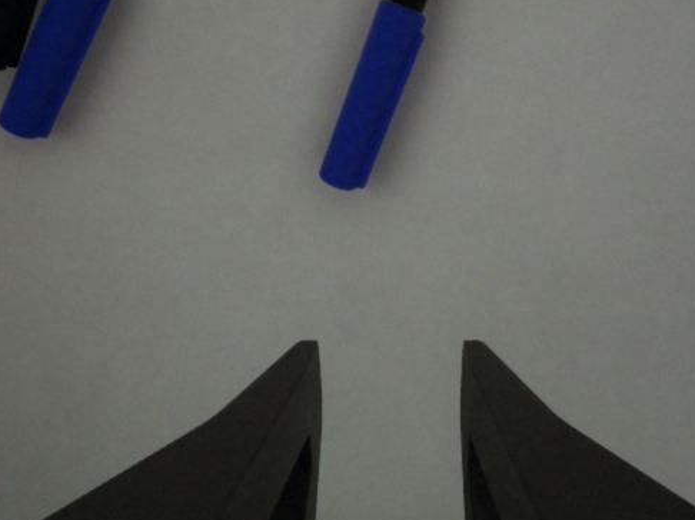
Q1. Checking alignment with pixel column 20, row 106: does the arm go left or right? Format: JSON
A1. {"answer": "left"}

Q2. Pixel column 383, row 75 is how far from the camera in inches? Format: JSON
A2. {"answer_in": 7.5}

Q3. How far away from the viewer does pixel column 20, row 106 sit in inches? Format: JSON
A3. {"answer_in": 7.7}

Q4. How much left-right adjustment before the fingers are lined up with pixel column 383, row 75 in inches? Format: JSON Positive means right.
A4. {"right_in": -0.1}

